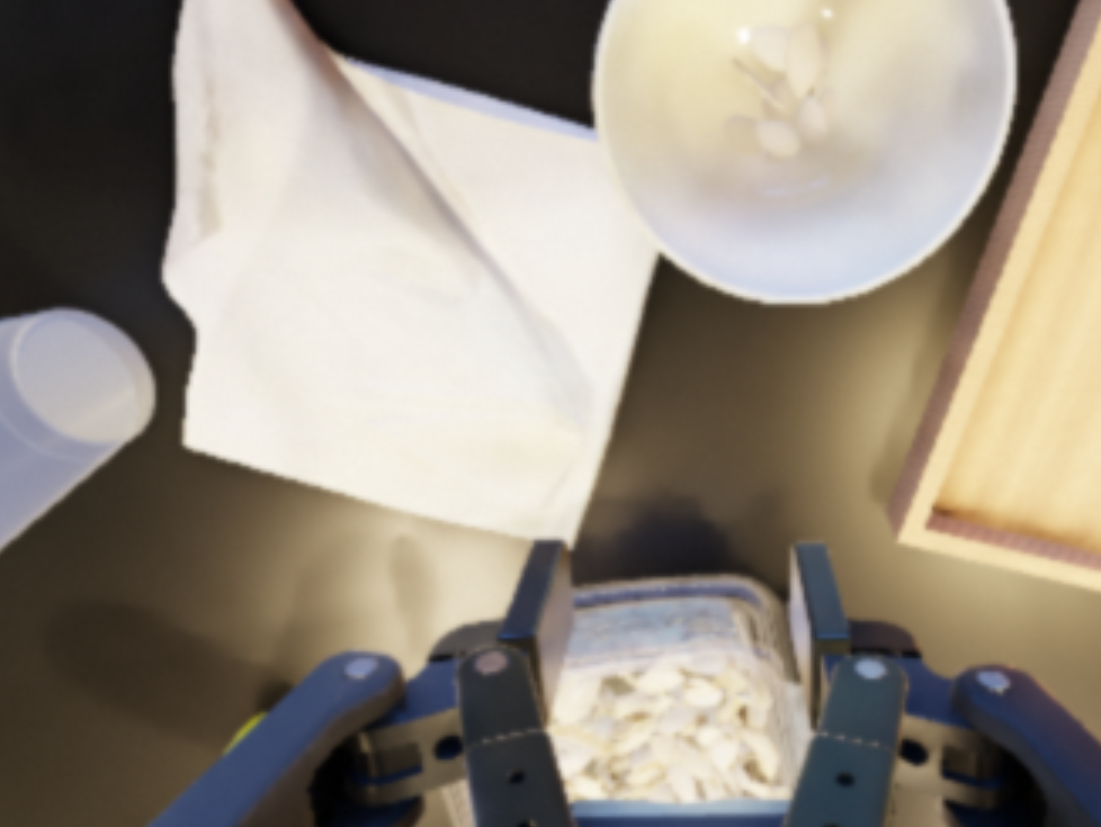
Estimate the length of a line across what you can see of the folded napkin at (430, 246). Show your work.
Actual span ≈ 17.3 cm
Endpoints: (179, 181), (644, 302)
Span in the image = sqrt((644 - 179)^2 + (302 - 181)^2) = 480 px
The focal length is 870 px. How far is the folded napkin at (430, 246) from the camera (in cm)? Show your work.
Depth = focal length * actual span / span in the image = 870 * 17.3 / 480 = 31.4 cm
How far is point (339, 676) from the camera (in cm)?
13.5
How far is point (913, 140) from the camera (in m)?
0.278
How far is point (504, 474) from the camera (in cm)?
35.6
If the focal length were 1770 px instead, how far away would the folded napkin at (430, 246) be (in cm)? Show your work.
Depth = focal length * actual span / span in the image = 1770 * 17.3 / 480 = 63.8 cm
